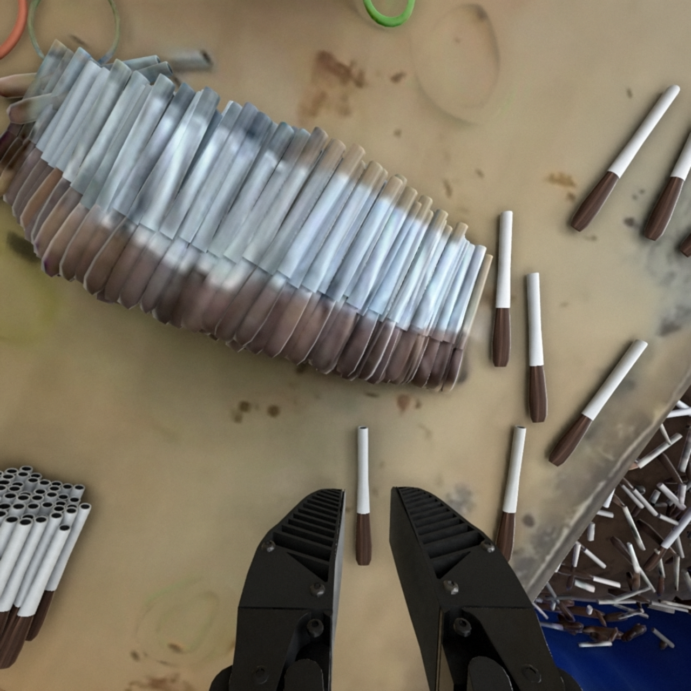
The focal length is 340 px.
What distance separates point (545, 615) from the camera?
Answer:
about 333 mm
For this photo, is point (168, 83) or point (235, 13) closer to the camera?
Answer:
point (168, 83)
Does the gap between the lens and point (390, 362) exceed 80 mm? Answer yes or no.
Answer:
yes
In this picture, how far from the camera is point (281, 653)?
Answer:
about 68 mm
